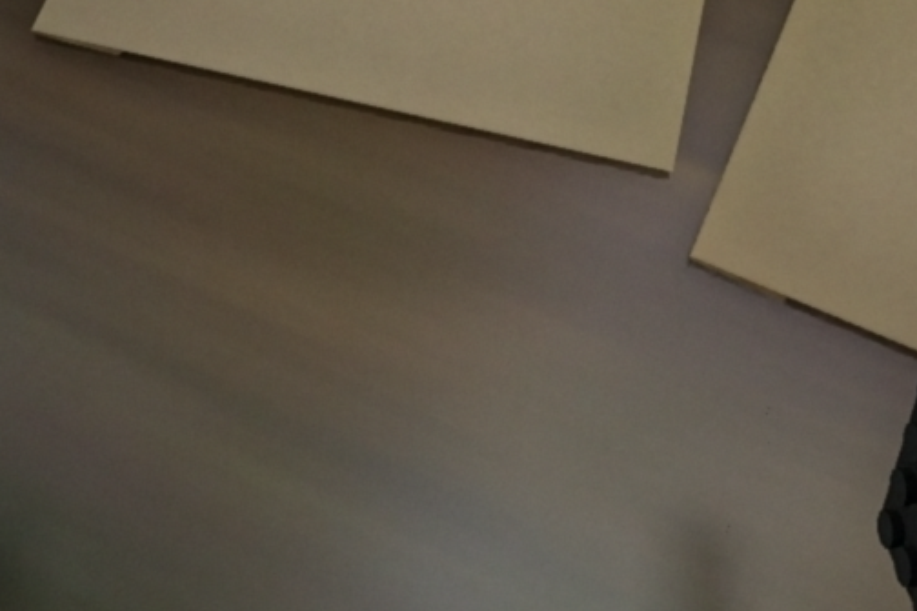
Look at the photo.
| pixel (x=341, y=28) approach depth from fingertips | 9 cm |
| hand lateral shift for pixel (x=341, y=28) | Left: 1 cm |
